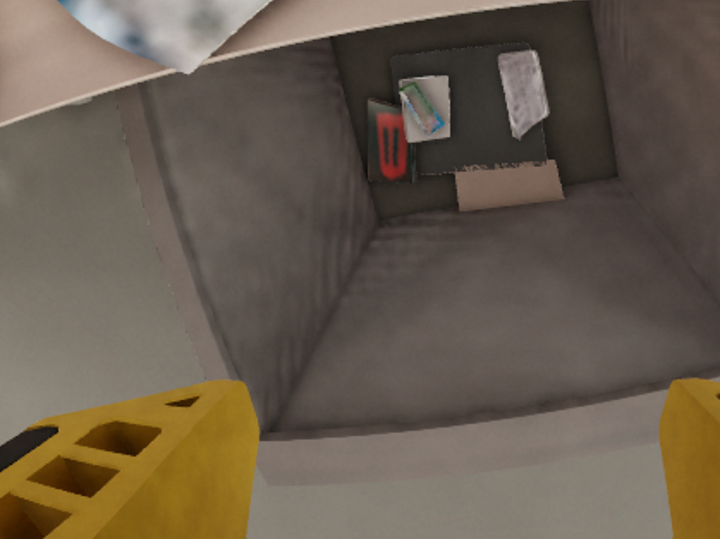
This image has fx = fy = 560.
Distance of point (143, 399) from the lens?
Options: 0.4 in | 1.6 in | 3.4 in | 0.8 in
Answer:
3.4 in
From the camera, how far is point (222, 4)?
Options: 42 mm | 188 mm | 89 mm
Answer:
188 mm
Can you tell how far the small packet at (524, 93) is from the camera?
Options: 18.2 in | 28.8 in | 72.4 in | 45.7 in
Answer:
28.8 in
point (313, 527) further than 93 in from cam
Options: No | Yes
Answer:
No
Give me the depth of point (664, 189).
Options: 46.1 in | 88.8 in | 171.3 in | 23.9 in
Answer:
23.9 in
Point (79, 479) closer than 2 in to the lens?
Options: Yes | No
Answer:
No
